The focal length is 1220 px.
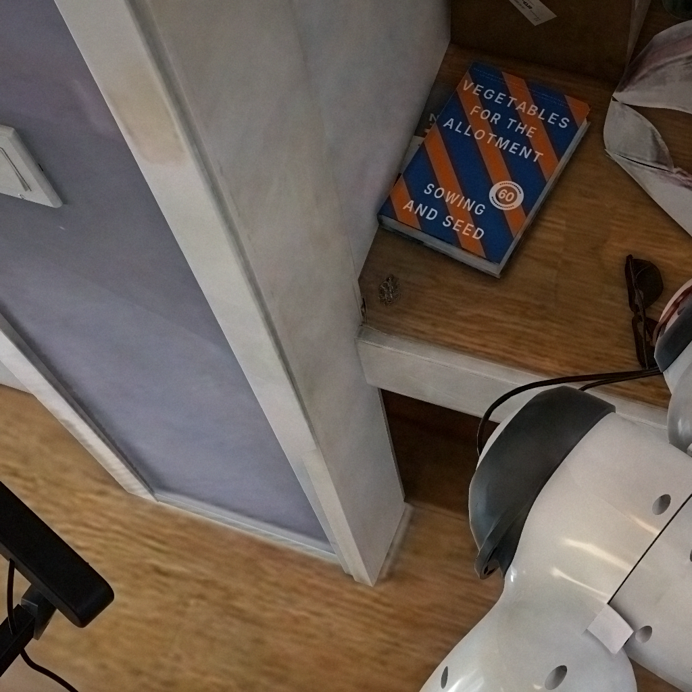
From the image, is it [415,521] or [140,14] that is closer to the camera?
[140,14]

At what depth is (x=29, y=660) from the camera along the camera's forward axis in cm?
96.9

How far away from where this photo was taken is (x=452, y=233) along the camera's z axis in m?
1.373

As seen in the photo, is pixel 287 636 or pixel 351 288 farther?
pixel 287 636

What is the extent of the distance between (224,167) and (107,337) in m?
0.525

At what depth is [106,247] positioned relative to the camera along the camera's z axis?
1.125 m

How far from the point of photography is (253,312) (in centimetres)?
109.0

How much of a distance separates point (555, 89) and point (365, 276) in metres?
0.336

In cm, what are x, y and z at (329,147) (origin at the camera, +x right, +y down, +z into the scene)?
(-1.6, -19.2, 118.1)

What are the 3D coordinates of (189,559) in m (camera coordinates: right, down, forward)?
(-0.266, 0.362, 2.069)

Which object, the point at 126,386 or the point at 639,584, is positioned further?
the point at 126,386

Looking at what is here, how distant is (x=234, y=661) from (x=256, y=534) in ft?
0.701

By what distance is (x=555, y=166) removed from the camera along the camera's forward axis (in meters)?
1.392

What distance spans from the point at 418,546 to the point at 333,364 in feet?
2.494

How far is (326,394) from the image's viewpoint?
135.9 cm

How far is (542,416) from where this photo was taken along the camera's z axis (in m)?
0.666

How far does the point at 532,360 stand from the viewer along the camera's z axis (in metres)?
1.341

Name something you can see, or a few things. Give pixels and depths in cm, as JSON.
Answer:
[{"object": "sunglasses", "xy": [649, 280], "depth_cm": 136.0}, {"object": "book", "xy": [465, 201], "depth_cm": 138.8}, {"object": "crumpled white sheet", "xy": [659, 79], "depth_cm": 142.5}, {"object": "paper clips", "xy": [387, 290], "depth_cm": 138.0}]
